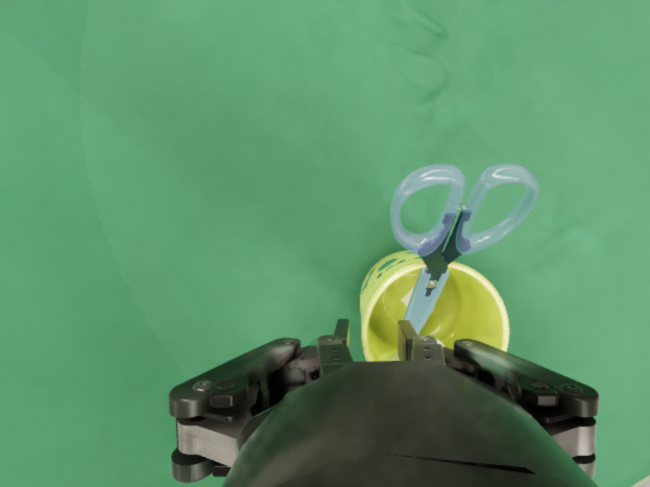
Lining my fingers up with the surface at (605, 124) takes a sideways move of 197 millimeters to the right.
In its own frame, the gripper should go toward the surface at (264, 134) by 86 millimeters to the left and 142 millimeters up.
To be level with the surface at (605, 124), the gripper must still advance 90 millimeters.
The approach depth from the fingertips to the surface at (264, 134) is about 83 millimeters.
